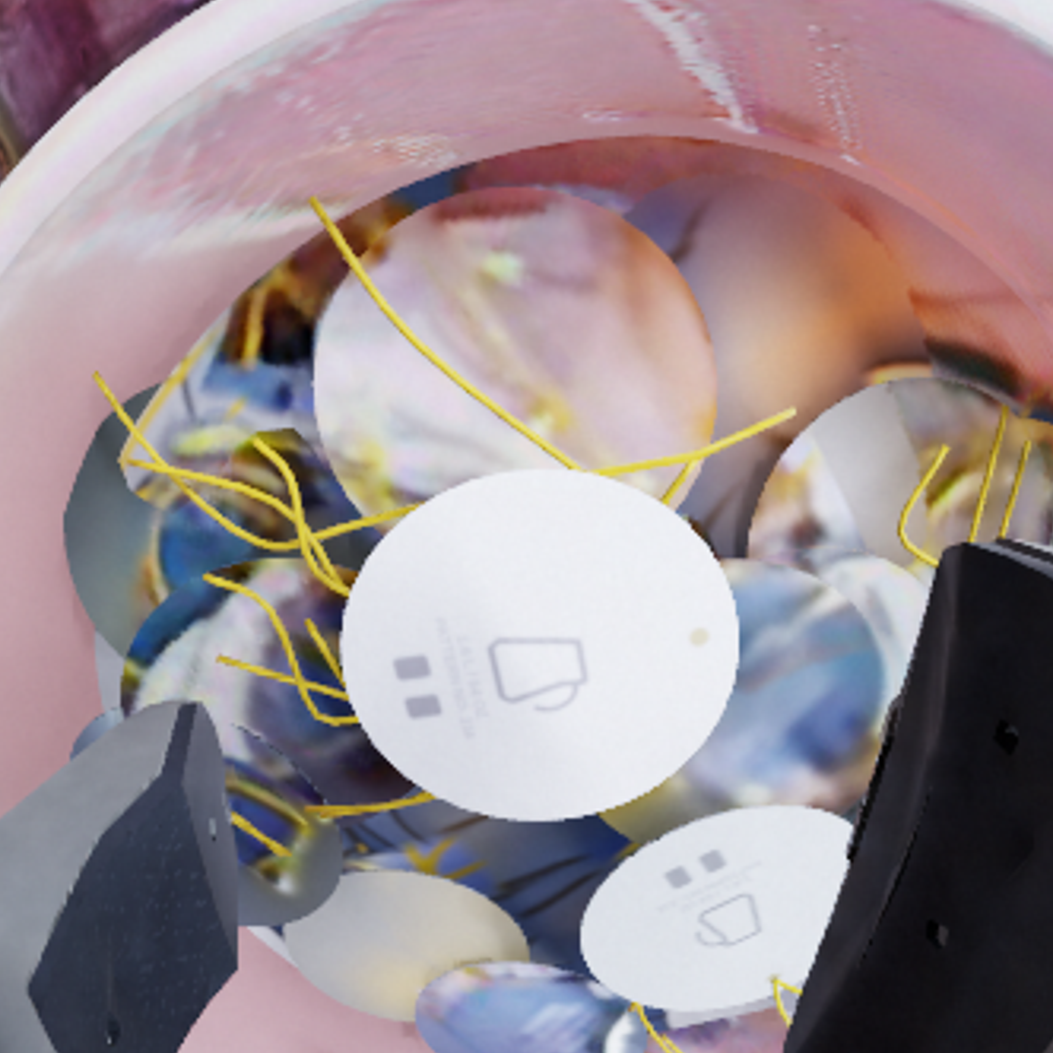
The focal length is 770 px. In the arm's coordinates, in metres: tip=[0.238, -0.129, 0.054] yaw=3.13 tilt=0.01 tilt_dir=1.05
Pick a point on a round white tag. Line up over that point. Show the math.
Round white tag: pixel (499, 607)
Where the gripper would land: (528, 639)
Error right in the image ≈ -0.004 m
Error up in the image ≈ 0.004 m
Image right, in the arm's axes = (cos(yaw), sin(yaw)) = (cos(3.13), sin(3.13)) = (-1.000, 0.012)
Image up, in the arm's axes = (-sin(yaw), cos(yaw)) = (-0.012, -1.000)
Move = error right × image right + error up × image up = -0.004 × (-1.000, 0.012) + 0.004 × (-0.012, -1.000) = (0.004, -0.004) m
Goal = tip + move = (0.238, -0.129) + (0.004, -0.004) = (0.242, -0.133) m
Distance to move = √(0.004² + (-0.004)²) = 0.006 m
Lined up already (within 0.02 m)? 0.006 < 0.02, so yes
